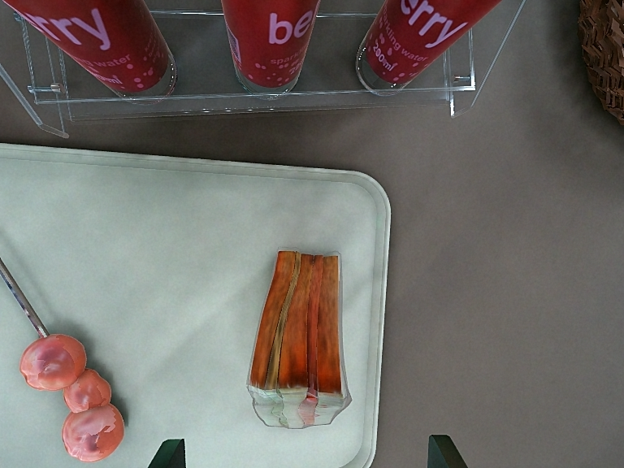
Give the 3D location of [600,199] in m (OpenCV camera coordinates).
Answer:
(0.295, -0.035, 0.280)

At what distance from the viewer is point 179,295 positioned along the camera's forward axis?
0.209 m

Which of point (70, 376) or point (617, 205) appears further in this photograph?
point (617, 205)

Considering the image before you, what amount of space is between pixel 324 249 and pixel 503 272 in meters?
0.180

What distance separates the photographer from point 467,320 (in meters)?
0.262

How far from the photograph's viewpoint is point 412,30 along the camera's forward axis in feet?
0.497

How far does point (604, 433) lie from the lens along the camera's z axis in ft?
1.004

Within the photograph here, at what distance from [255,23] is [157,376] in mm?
240

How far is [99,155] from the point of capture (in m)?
0.183

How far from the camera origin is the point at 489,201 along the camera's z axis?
0.843ft

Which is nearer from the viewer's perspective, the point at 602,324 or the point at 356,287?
the point at 356,287

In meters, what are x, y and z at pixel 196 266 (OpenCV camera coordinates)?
(-0.088, 0.024, 0.209)

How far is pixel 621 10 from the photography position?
0.205 m

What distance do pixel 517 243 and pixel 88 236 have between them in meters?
0.364

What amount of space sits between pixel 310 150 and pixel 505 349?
0.271 meters

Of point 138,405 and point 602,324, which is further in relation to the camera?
point 602,324

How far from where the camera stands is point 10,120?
7.28 inches
